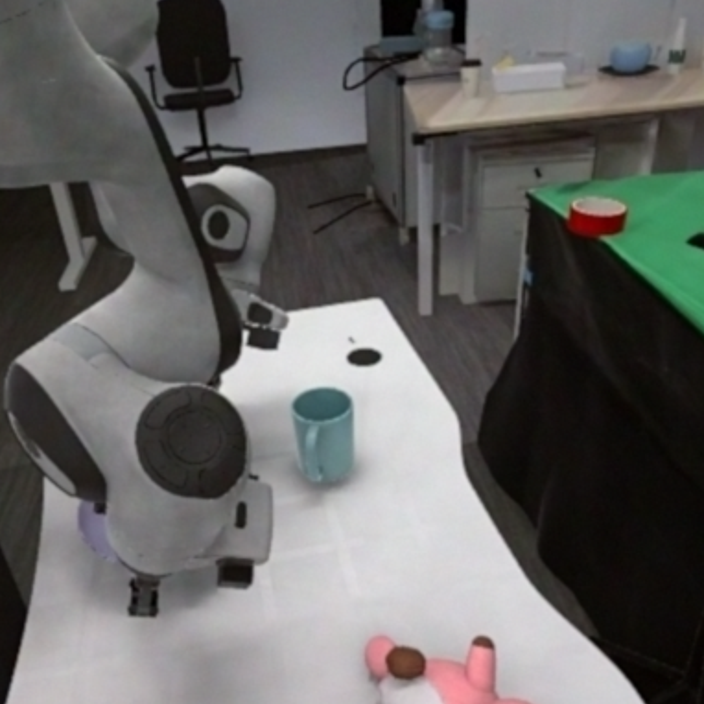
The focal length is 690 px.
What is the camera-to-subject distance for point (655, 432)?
3.729 feet

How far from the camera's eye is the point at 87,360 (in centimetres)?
43.5

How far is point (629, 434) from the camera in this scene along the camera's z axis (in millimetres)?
1211

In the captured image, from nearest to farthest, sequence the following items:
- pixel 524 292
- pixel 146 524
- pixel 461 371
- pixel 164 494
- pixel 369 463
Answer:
pixel 164 494 < pixel 146 524 < pixel 369 463 < pixel 524 292 < pixel 461 371

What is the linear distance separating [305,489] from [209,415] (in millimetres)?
467

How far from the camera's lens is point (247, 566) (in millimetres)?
553

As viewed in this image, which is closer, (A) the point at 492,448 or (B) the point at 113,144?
(B) the point at 113,144

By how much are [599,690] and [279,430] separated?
504 mm

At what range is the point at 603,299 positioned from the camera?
48.14 inches

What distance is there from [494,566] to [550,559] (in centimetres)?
91.4

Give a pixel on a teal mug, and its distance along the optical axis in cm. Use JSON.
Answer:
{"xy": [316, 448], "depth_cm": 80.2}

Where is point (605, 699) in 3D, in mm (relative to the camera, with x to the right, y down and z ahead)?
(218, 300, 616)

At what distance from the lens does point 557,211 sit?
1332 mm

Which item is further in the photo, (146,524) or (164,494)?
(146,524)

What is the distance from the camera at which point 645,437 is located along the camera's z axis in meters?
1.165

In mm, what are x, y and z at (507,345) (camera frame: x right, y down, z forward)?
(550, -24, 2489)

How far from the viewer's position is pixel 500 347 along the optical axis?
2481 millimetres

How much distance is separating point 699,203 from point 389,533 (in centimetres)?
93.5
